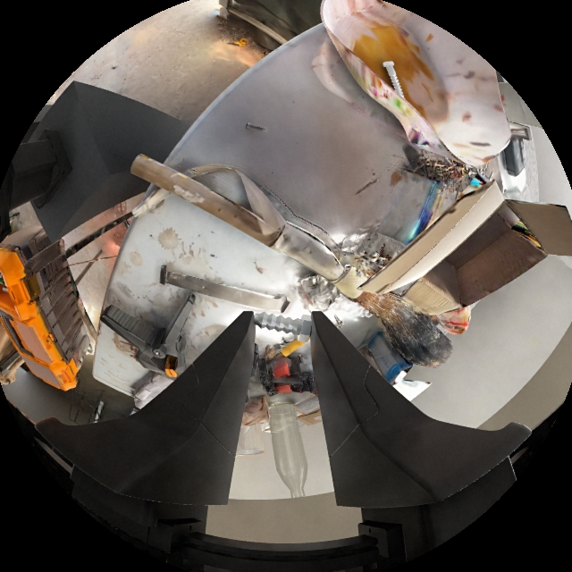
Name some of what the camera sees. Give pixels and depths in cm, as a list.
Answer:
- dark grey spring clamp (155,356): 21.6 cm
- brush (319,258): 18.3 cm
- short bolt (302,332): 7.7 cm
- grey metal flat bar (257,303): 23.5 cm
- clear bottle (286,462): 30.1 cm

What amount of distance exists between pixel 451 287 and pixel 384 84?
0.23 metres

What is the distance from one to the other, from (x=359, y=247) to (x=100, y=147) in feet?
0.97

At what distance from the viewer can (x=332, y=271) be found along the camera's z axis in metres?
0.19

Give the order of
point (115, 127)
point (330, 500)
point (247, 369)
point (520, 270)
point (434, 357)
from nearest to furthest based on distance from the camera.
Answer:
point (247, 369)
point (520, 270)
point (115, 127)
point (434, 357)
point (330, 500)

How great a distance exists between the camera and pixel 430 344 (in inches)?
9.33

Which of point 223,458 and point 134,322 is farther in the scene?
point 134,322

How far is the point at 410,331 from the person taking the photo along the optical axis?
22.2 cm

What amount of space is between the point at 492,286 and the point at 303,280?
0.22 meters

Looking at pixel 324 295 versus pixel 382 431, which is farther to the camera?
pixel 324 295

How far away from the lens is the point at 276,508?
0.53 meters

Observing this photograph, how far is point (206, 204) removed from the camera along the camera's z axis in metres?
0.15

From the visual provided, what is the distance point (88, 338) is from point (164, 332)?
513 mm

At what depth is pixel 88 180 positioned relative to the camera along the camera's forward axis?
0.394 feet

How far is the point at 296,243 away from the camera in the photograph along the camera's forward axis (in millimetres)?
173

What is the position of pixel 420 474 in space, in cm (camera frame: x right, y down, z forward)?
(1.8, 2.5, 1.5)

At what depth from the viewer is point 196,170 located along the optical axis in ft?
0.48

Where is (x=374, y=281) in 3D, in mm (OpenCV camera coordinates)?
(65, -3, 142)
